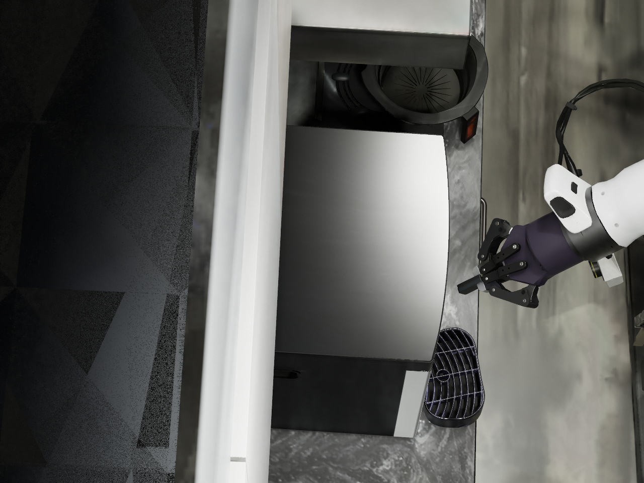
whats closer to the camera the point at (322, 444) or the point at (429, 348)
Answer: The point at (429, 348).
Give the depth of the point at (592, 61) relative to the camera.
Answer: Roughly 3.91m.
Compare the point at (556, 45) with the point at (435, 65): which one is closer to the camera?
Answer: The point at (435, 65).
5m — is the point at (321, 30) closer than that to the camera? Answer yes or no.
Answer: Yes.
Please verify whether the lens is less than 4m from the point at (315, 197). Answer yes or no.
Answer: Yes.
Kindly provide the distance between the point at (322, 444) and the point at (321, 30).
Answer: Roughly 0.64m.
